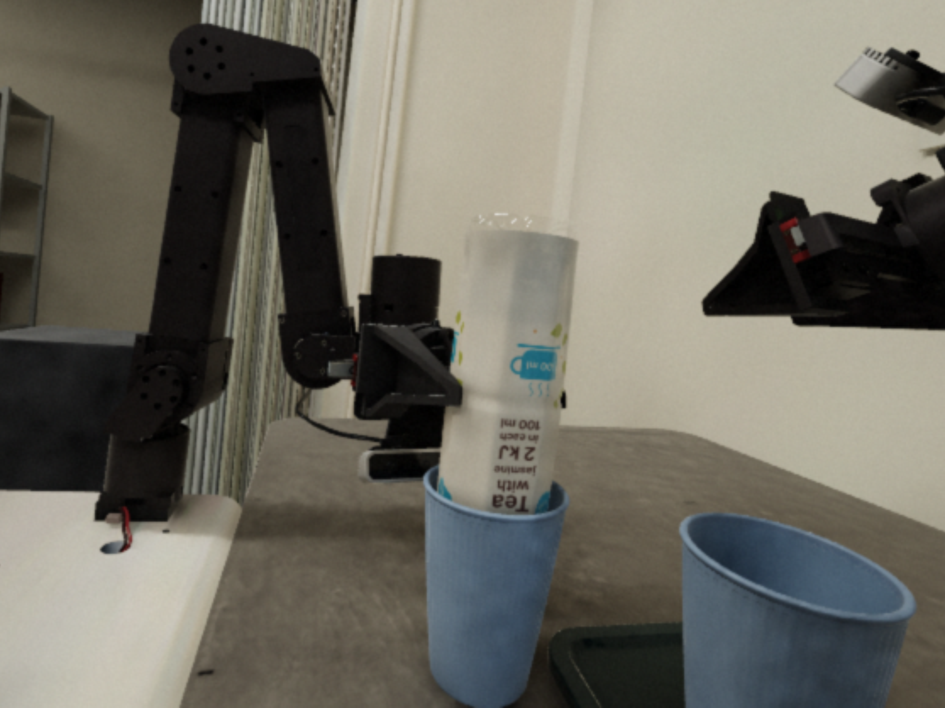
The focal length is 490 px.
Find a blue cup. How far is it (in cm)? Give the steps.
Location: (507, 561)
Endpoints: (427, 583), (546, 598)
Apparent span = √((546 − 427)² + (598 − 583)²) = 120 px
Real span ≈ 6.4 cm
Depth = focal length × real span / apparent span = 490 × 6.4 / 120 = 26.1 cm
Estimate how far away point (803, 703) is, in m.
0.182
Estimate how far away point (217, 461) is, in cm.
141.8
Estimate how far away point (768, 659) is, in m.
0.187
